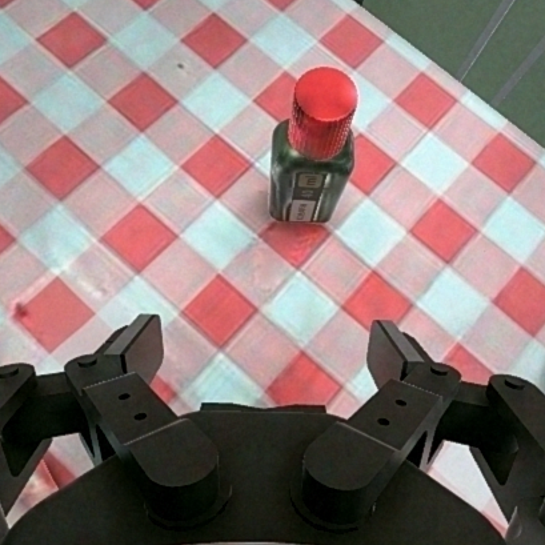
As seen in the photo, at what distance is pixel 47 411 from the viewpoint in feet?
0.309

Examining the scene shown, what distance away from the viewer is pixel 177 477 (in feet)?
0.173

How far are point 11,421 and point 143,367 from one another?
0.133 ft

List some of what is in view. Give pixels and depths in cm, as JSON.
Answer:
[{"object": "black bottle", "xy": [305, 189], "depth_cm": 23.3}]

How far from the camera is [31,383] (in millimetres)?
94

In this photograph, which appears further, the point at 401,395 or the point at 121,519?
the point at 401,395

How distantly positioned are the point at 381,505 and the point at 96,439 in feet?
0.212

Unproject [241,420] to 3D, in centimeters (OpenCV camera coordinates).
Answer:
(-0.7, 3.5, 7.9)

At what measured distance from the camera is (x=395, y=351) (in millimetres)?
117

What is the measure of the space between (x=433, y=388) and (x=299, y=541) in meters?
0.058

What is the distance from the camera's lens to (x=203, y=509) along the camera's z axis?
5.4 cm

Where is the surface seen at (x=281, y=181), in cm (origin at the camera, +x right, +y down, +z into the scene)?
(0.5, -5.0, 22.7)

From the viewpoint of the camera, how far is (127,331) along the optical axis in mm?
125

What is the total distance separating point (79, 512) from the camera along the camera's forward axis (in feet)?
0.180

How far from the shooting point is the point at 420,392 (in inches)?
3.23

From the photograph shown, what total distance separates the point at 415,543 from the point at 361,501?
10 millimetres

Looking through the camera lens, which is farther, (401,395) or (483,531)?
(401,395)
